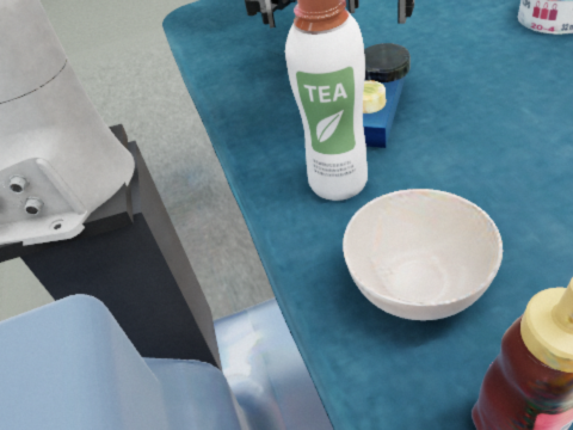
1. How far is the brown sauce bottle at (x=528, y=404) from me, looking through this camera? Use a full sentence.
The brown sauce bottle at (x=528, y=404) lies at roughly 278 millimetres from the camera.
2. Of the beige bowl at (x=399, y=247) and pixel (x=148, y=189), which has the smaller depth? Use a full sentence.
Weighing the beige bowl at (x=399, y=247) against pixel (x=148, y=189) for camera distance, the nearer is the beige bowl at (x=399, y=247).
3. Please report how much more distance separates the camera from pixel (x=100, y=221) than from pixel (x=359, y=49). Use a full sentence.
The depth gap between pixel (x=359, y=49) and the farther pixel (x=100, y=221) is 114 millimetres.
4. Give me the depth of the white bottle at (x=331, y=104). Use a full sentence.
From the viewpoint of this photo, the white bottle at (x=331, y=104) is 442 millimetres away.
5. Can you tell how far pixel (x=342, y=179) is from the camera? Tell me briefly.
Looking through the camera, pixel (x=342, y=179) is about 503 millimetres away.
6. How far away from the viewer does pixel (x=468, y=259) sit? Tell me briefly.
The camera is separated from pixel (x=468, y=259) by 429 millimetres.
